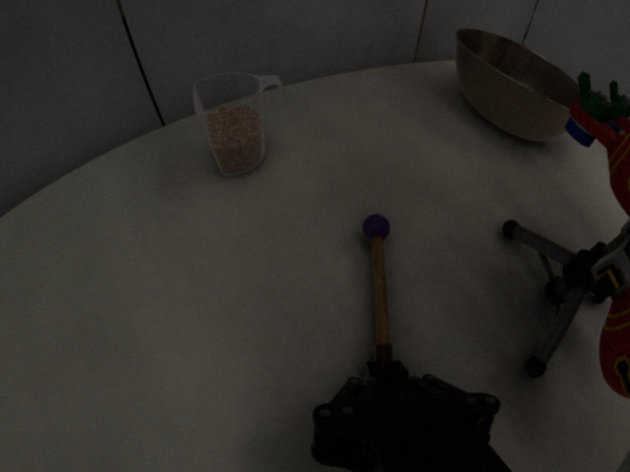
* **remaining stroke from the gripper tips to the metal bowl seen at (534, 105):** 7.8 centimeters
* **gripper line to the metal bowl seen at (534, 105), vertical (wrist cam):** Up by 24.1 centimeters
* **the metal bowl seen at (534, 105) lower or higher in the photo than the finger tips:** Higher
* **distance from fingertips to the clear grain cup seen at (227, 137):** 21.7 centimeters
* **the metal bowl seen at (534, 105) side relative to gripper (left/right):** Right
